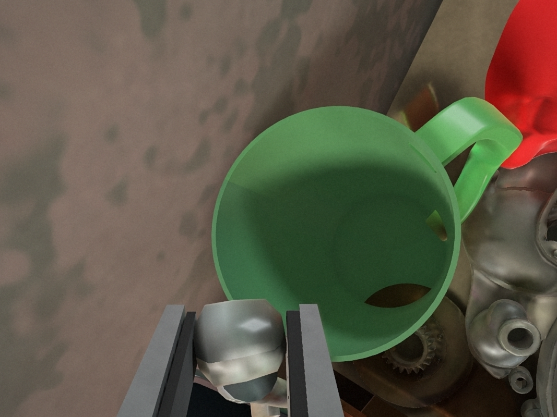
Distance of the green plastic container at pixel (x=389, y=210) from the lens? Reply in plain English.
Depth: 0.409 m.
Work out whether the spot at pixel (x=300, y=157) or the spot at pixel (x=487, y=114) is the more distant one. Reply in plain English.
My answer is the spot at pixel (x=300, y=157).
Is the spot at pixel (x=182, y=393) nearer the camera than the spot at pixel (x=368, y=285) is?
yes
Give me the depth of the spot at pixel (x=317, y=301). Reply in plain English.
That's 0.344 m.
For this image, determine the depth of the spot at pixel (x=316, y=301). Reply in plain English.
About 0.342 m.
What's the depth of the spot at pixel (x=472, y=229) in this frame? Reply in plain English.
0.354 m, roughly.
